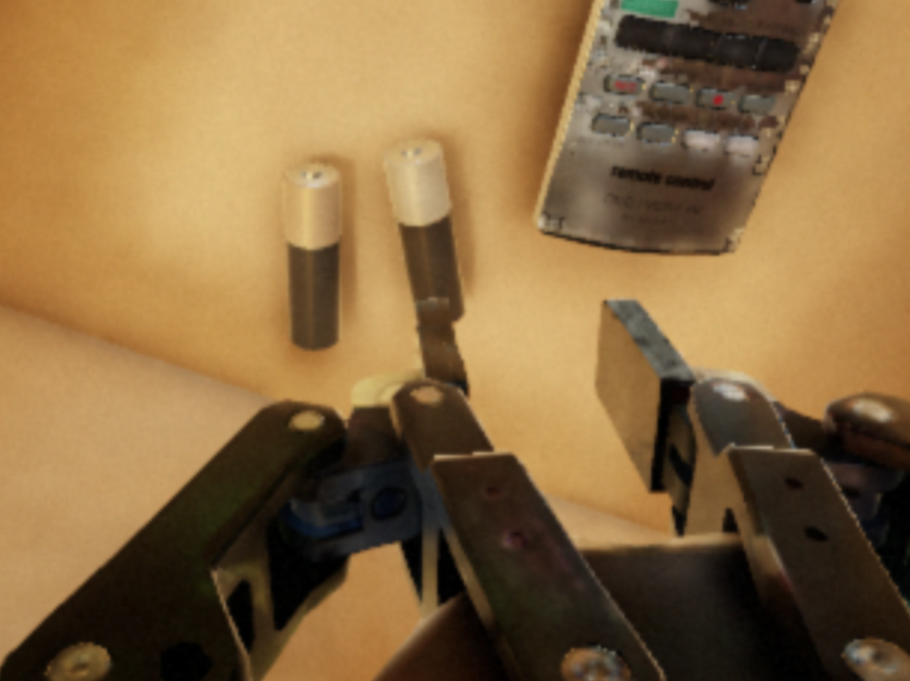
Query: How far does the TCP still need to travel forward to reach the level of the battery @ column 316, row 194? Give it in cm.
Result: ~3.6 centimeters
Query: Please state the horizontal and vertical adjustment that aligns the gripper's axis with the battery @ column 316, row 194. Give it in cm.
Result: 4.3 centimeters left, then 2.2 centimeters up
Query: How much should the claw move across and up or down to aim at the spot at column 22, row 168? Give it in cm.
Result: 11.4 centimeters left, then 2.7 centimeters up
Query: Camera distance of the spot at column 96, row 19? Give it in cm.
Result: ~18.4 centimeters
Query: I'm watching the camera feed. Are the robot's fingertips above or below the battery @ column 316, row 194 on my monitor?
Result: below
